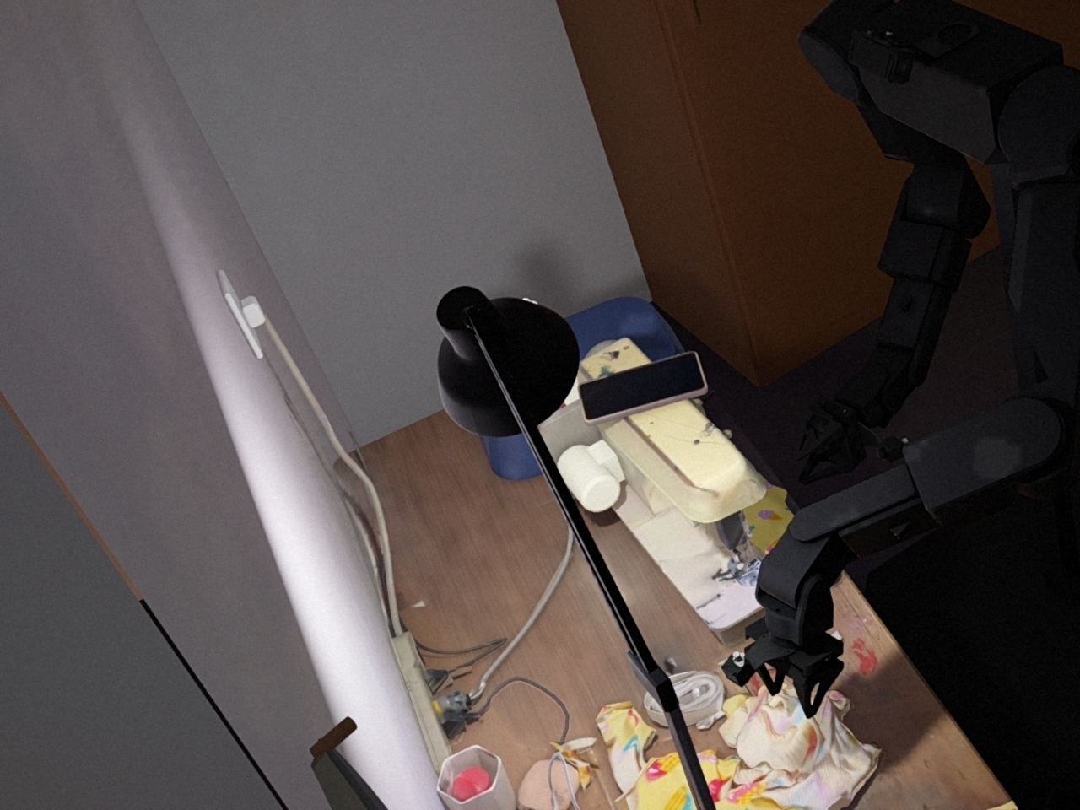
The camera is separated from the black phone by 6.8 ft.
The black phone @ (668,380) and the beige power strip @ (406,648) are 1.8 ft apart.
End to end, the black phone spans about 0.6 ft.
